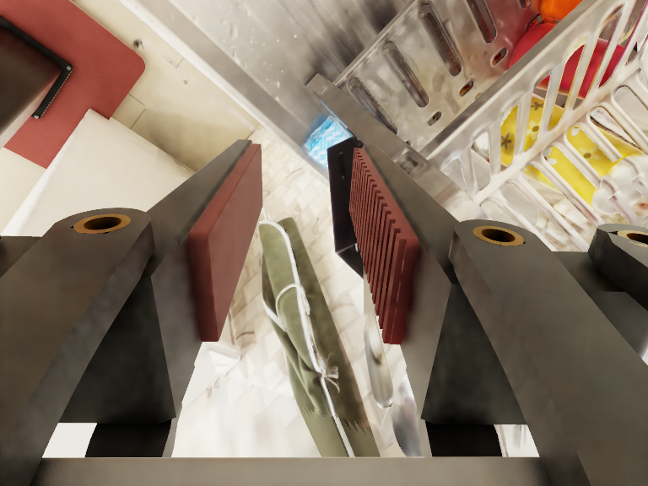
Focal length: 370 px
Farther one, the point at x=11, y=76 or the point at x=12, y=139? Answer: the point at x=12, y=139
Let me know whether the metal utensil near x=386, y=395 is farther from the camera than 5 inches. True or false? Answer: true
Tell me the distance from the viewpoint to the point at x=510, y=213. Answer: 14.4 inches
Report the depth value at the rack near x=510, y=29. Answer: 16.4 inches
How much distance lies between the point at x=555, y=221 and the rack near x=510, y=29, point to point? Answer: 8.8 inches
